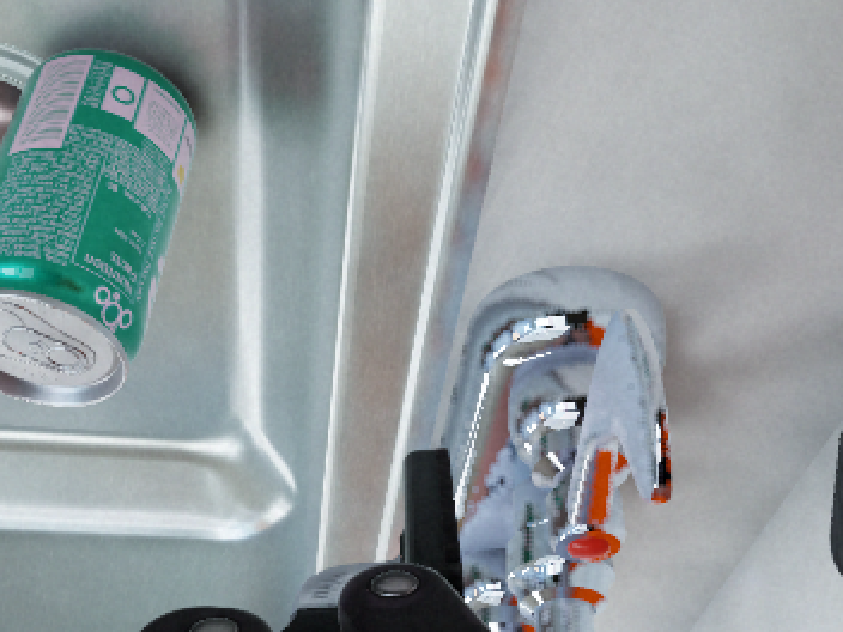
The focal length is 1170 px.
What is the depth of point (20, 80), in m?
0.393
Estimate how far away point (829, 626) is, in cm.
35.9
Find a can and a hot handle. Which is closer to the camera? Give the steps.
Can: at (87, 281), depth ~ 32.4 cm
Hot handle: at (592, 436), depth ~ 24.6 cm
Comparison: 24.6 < 32.4
Closer: hot handle
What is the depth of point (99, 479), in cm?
55.9
